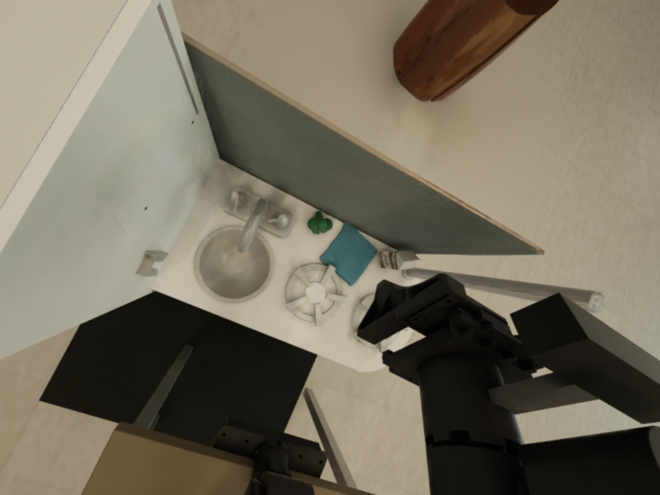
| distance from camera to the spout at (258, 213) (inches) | 15.4 |
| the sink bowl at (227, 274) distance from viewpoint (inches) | 22.6 |
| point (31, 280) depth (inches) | 7.0 |
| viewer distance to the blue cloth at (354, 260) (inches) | 23.7 |
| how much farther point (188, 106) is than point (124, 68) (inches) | 4.6 |
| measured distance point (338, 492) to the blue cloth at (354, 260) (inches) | 16.4 |
